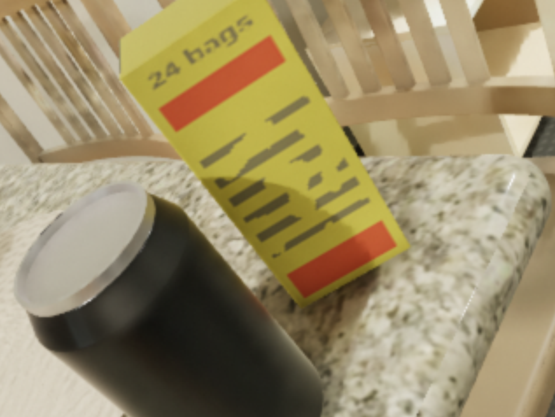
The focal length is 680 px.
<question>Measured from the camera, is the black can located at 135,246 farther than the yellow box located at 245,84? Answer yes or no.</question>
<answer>No</answer>
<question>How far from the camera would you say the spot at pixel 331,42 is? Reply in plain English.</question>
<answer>The spot at pixel 331,42 lies at roughly 168.9 cm from the camera.</answer>
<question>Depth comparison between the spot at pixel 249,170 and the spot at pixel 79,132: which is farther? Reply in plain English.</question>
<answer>From the camera's viewpoint, the farther of the spot at pixel 249,170 and the spot at pixel 79,132 is the spot at pixel 79,132.</answer>
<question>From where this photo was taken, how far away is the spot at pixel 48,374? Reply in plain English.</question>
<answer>Looking through the camera, the spot at pixel 48,374 is about 39.2 cm away.</answer>
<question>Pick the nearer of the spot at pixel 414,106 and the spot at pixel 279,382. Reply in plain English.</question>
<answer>Of the spot at pixel 414,106 and the spot at pixel 279,382, the lower depth value goes to the spot at pixel 279,382.</answer>
